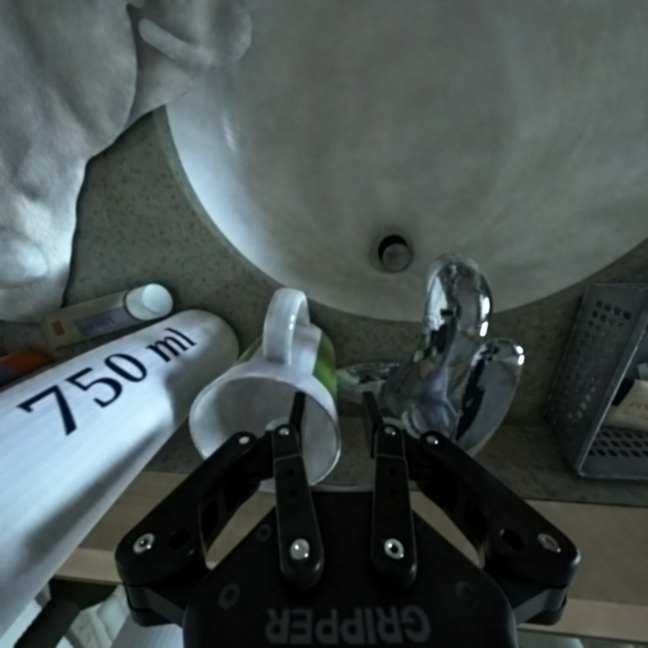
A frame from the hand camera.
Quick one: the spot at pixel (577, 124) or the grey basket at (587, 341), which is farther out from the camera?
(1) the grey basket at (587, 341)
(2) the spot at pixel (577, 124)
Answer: 2
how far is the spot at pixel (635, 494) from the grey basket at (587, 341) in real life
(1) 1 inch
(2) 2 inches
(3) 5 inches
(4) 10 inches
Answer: 3
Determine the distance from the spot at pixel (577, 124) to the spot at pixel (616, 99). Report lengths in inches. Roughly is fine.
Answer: 1 inch
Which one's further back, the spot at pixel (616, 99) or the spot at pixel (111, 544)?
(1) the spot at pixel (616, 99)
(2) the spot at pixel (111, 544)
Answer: 1
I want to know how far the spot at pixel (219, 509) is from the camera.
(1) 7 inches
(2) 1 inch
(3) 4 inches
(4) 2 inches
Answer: 3
